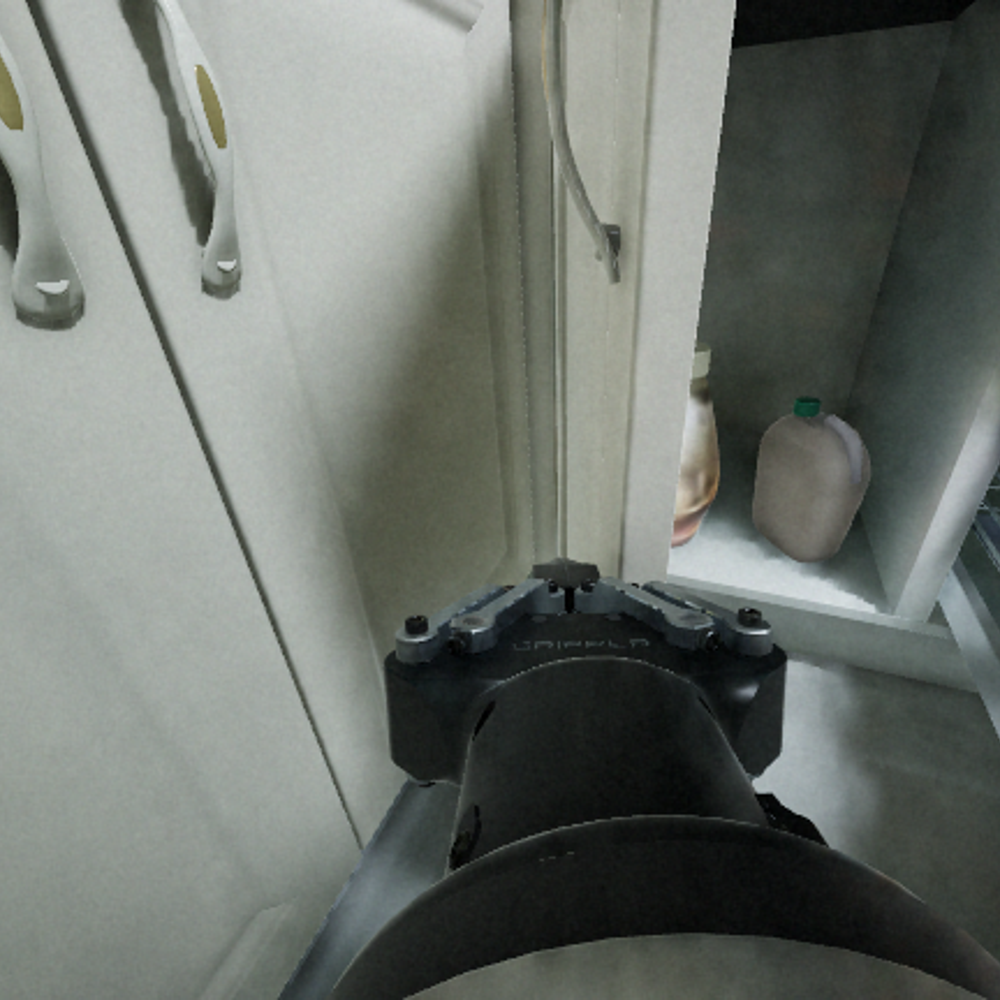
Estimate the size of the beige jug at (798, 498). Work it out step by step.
Physical size ~ 17.6 cm
Edge pixels: (777, 545), (836, 416)
Size in pixels = sqrt((836 - 777)**2 + (545 - 416)**2) = 142 px
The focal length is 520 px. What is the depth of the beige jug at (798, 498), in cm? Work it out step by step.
Distance from the camera = focal length * physical size / size in pixels = 520 * 17.6 / 142 = 64.5 cm
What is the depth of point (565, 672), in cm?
8.9
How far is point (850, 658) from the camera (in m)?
0.65
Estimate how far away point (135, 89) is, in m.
0.18
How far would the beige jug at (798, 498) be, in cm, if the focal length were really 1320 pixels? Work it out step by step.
Distance from the camera = focal length * physical size / size in pixels = 1320 * 17.6 / 142 = 163.6 cm
